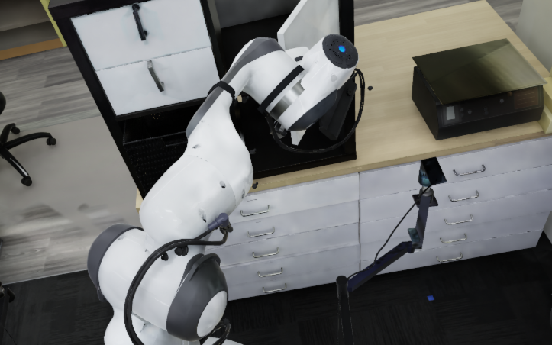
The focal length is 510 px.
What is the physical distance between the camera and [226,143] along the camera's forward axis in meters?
0.731

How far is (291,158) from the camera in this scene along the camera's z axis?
1779 mm

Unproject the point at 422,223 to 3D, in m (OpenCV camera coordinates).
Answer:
(0.301, 0.105, 1.077)

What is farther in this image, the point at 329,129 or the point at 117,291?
the point at 329,129

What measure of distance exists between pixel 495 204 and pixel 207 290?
166.2 centimetres

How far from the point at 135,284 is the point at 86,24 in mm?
884

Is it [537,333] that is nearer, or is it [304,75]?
[304,75]

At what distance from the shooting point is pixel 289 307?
238.9 centimetres

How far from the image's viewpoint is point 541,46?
220.6cm

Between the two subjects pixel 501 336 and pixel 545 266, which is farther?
pixel 545 266

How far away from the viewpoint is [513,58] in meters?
1.777

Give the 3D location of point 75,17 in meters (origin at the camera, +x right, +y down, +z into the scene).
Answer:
(-0.507, -0.392, 1.257)

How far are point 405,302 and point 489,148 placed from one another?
0.867m

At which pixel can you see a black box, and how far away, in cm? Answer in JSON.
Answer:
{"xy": [466, 95], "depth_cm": 167.8}

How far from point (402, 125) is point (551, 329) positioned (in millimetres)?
1102

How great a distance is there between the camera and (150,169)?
156.2cm

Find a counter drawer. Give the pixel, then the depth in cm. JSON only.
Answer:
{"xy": [540, 182], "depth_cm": 197.4}

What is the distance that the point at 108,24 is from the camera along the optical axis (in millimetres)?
1285

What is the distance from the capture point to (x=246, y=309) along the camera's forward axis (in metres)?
2.411
